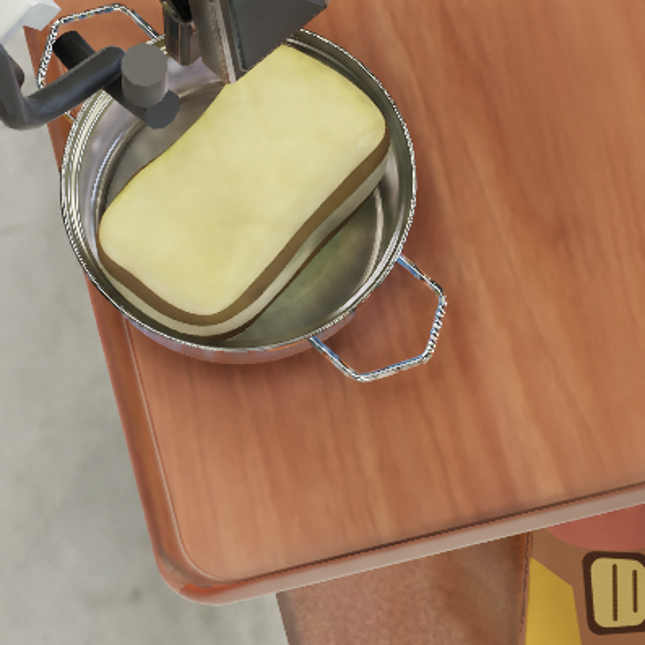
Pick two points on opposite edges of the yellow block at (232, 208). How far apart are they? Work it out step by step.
Physical size ≈ 8.6 cm
Opposite edges: (135, 306), (355, 86)
Apparent size = √((355 - 135)² + (306 - 86)²) = 311 px
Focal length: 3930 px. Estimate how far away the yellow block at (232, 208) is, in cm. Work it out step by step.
Depth = focal length × physical size / apparent size = 3930 × 8.6 / 311 = 108.7 cm
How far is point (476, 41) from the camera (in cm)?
113.9
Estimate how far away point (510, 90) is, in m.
1.134
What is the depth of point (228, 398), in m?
1.112
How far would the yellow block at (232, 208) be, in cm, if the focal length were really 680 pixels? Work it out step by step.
Depth = focal length × physical size / apparent size = 680 × 8.6 / 311 = 18.8 cm
